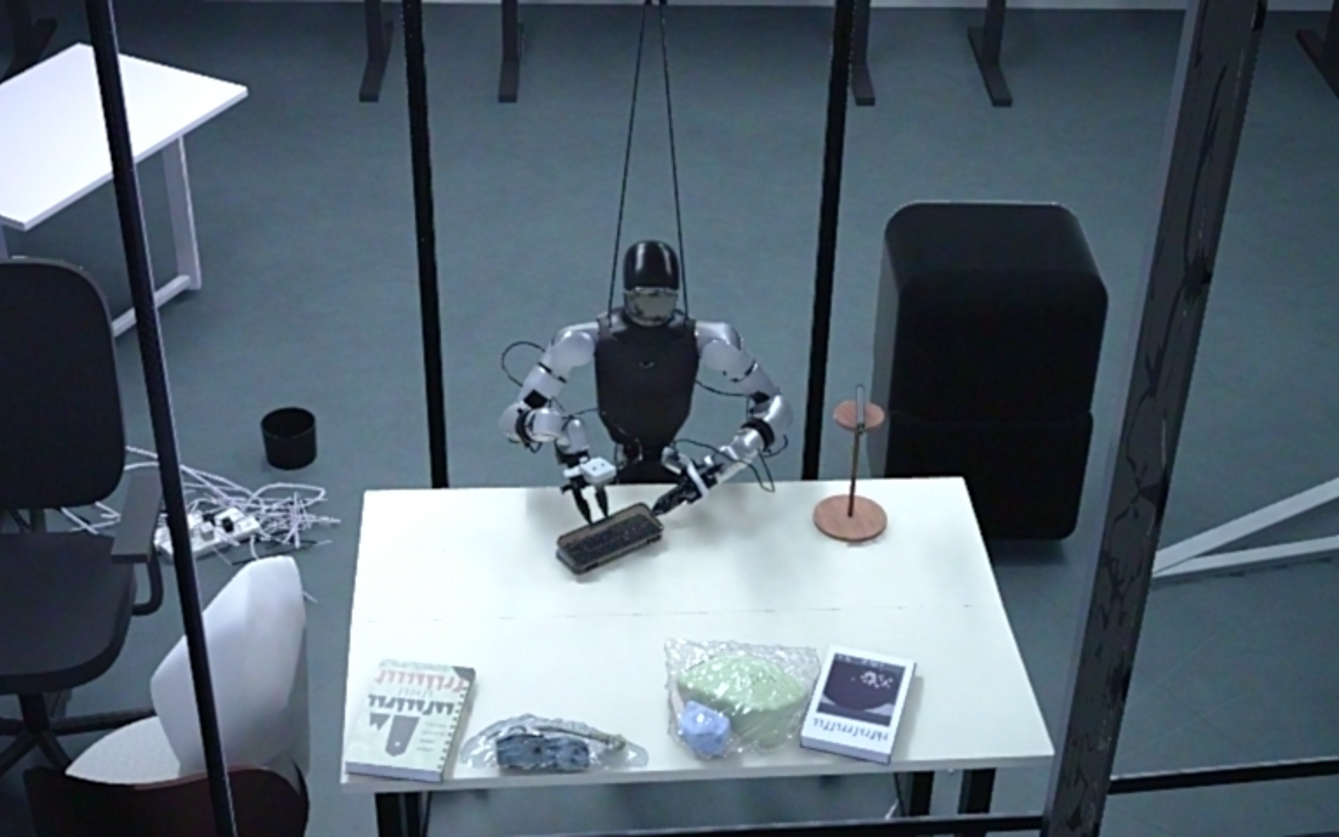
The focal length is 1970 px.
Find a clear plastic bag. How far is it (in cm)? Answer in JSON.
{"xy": [598, 748], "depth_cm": 324.2}
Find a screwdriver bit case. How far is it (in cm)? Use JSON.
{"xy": [576, 557], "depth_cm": 367.1}
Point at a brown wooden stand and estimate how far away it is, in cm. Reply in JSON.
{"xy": [862, 525], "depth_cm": 381.0}
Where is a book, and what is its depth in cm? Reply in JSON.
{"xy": [870, 722], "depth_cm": 333.6}
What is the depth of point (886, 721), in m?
3.340
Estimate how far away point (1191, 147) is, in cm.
252.1
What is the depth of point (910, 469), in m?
4.800
